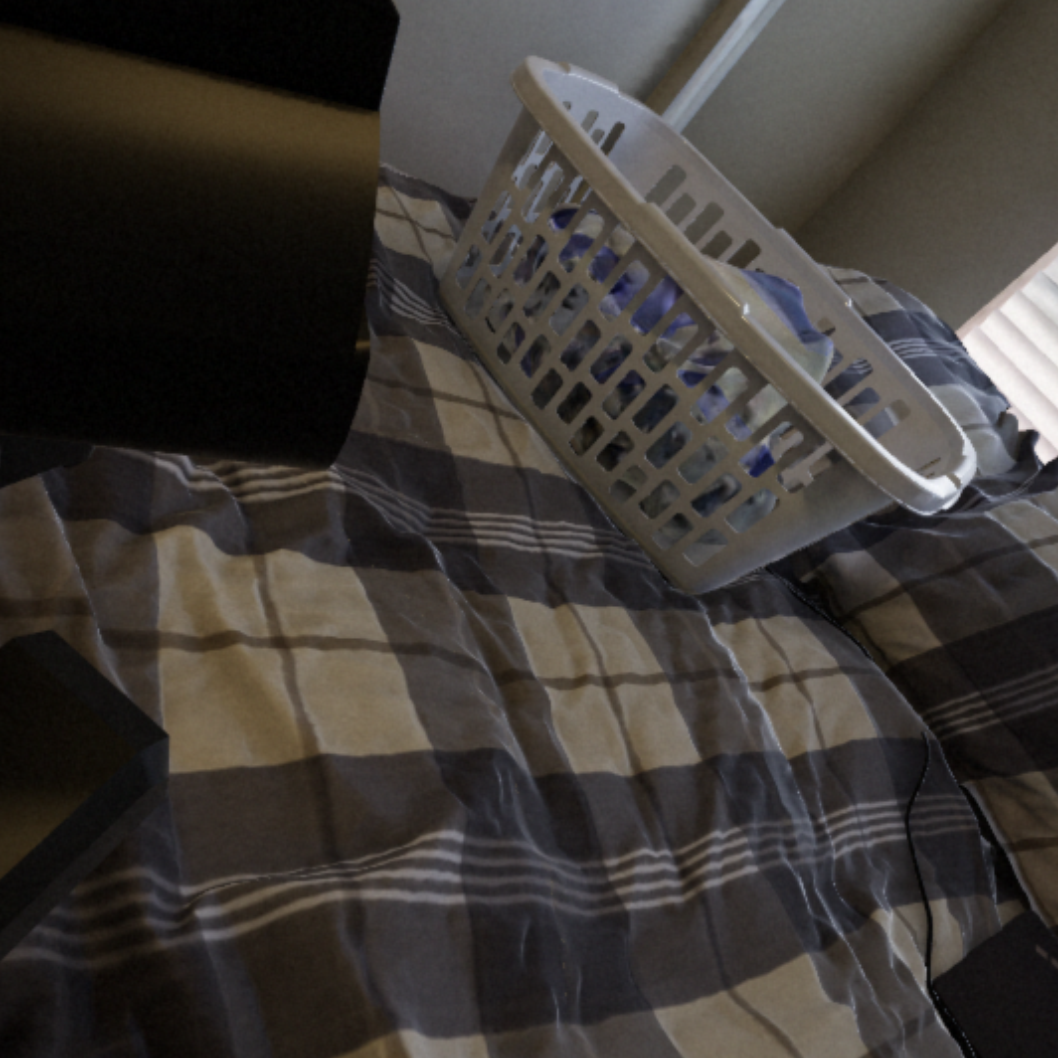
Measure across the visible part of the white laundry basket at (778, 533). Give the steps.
Real size ≈ 49.2 cm
Edge pixels: (501, 147), (837, 530)
Size in pixels = √((837 - 501)² + (530 - 147)²) = 509 px
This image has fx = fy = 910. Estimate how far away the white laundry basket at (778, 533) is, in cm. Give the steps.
Distance from the camera = focal length · real size / size in pixels = 910 · 49.2 / 509 = 88.0 cm
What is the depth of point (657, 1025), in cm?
53.5
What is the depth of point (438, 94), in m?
1.587
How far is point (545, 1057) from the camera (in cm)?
45.0
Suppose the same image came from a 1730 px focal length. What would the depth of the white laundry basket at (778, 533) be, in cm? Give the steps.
Distance from the camera = focal length · real size / size in pixels = 1730 · 49.2 / 509 = 167.2 cm
